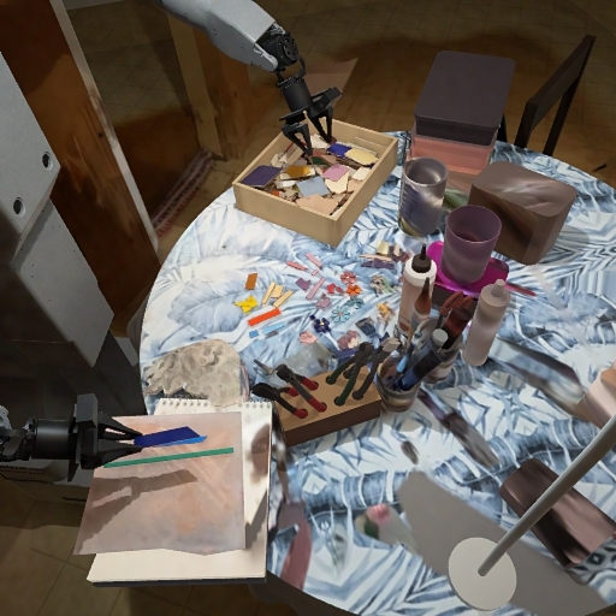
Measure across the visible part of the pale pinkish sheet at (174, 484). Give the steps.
Actual size ≈ 26.0 cm
Edges: (90, 487), (243, 482)
Size in pixels = √((243 − 90)² + (487 − 482)²) = 153 px
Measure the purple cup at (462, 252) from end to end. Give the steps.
Actual size ≈ 15.2 cm
Edges: (451, 280), (481, 206)
Size in pixels = √((481 − 451)² + (280 − 206)²) = 80 px
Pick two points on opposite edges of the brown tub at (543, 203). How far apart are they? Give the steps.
Actual size ≈ 21.4 cm
Edges: (470, 190), (560, 231)
Size in pixels = √((560 − 470)² + (231 − 190)²) = 99 px
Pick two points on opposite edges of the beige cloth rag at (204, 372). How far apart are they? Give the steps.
Actual size ≈ 21.6 cm
Edges: (143, 370), (247, 374)
Size in pixels = √((247 − 143)² + (374 − 370)²) = 104 px
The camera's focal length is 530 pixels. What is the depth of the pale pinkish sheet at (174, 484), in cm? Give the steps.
Depth = focal length × actual size / size in pixels = 530 × 26.0 / 153 = 90.1 cm
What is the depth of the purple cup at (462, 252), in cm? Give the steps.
Depth = focal length × actual size / size in pixels = 530 × 15.2 / 80 = 100.7 cm
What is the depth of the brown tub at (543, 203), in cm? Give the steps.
Depth = focal length × actual size / size in pixels = 530 × 21.4 / 99 = 114.6 cm
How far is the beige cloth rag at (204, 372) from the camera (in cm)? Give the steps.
Depth = focal length × actual size / size in pixels = 530 × 21.6 / 104 = 110.1 cm
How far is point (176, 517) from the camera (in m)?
0.87
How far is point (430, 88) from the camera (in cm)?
119.1
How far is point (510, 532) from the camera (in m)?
0.65
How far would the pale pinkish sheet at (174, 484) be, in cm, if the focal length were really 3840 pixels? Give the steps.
Depth = focal length × actual size / size in pixels = 3840 × 26.0 / 153 = 652.5 cm
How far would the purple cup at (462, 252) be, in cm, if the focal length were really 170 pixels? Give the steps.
Depth = focal length × actual size / size in pixels = 170 × 15.2 / 80 = 32.3 cm
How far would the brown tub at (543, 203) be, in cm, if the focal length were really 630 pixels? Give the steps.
Depth = focal length × actual size / size in pixels = 630 × 21.4 / 99 = 136.2 cm
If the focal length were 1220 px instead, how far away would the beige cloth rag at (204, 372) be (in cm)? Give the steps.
Depth = focal length × actual size / size in pixels = 1220 × 21.6 / 104 = 253.4 cm
